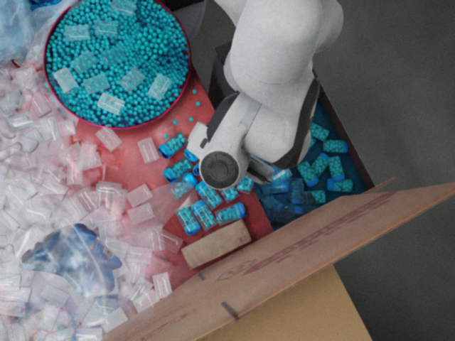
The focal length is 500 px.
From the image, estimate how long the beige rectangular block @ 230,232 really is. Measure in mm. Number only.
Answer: 156
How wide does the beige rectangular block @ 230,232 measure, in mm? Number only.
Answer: 55
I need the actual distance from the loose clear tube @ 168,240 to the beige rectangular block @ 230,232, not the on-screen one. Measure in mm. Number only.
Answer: 144
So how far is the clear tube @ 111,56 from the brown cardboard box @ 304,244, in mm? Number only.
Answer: 632
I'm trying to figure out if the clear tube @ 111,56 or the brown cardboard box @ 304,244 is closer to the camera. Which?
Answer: brown cardboard box
